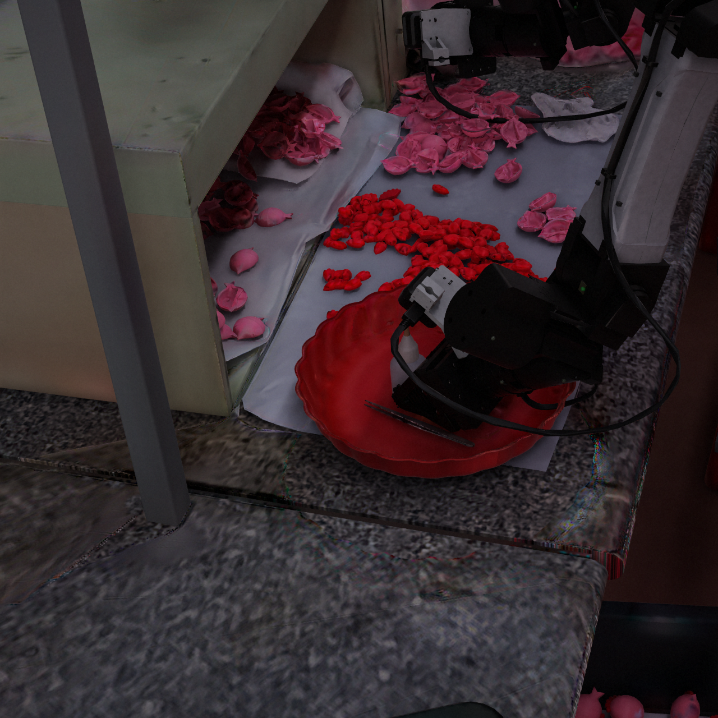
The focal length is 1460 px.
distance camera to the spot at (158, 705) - 1.10 meters
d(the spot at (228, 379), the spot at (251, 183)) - 0.37 meters
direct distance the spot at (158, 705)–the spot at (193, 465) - 0.26 meters
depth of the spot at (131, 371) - 1.14 meters
